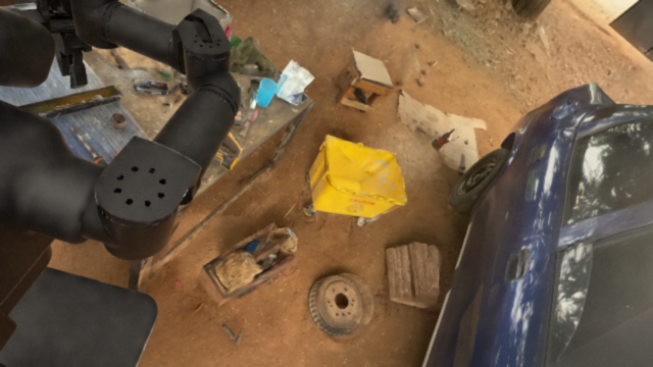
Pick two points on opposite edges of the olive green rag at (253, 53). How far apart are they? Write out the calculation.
Physical size ~ 16.1 cm
Opposite edges: (253, 36), (253, 76)
Apparent size = 76 - 36 = 40 px
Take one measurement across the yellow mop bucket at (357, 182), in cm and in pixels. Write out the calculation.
Physical size ~ 59.7 cm
Opposite edges: (306, 172), (405, 192)
Apparent size = sqrt((405 - 306)**2 + (192 - 172)**2) = 101 px
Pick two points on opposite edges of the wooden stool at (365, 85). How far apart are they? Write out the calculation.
Physical size ~ 42.9 cm
Opposite edges: (338, 74), (388, 94)
Apparent size = sqrt((388 - 338)**2 + (94 - 74)**2) = 54 px
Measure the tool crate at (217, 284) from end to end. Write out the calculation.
Physical size ~ 47.3 cm
Opposite edges: (204, 289), (295, 235)
Apparent size = sqrt((295 - 204)**2 + (289 - 235)**2) = 106 px
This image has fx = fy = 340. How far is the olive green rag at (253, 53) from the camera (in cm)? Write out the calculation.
Depth = focal length * physical size / apparent size = 340 * 16.1 / 40 = 136.9 cm
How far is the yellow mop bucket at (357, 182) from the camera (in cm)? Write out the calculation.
Depth = focal length * physical size / apparent size = 340 * 59.7 / 101 = 201.0 cm
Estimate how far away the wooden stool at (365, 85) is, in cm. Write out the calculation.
Depth = focal length * physical size / apparent size = 340 * 42.9 / 54 = 270.1 cm
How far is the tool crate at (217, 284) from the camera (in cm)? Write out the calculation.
Depth = focal length * physical size / apparent size = 340 * 47.3 / 106 = 151.7 cm
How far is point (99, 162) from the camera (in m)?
0.888
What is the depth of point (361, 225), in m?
2.131
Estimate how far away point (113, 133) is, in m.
0.971
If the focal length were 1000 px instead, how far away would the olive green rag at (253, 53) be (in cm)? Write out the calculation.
Depth = focal length * physical size / apparent size = 1000 * 16.1 / 40 = 402.5 cm
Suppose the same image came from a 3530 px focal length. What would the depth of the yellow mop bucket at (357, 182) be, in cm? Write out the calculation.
Depth = focal length * physical size / apparent size = 3530 * 59.7 / 101 = 2086.5 cm
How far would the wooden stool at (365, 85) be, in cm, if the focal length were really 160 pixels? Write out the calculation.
Depth = focal length * physical size / apparent size = 160 * 42.9 / 54 = 127.1 cm
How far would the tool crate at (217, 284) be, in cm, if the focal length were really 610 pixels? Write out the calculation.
Depth = focal length * physical size / apparent size = 610 * 47.3 / 106 = 272.2 cm
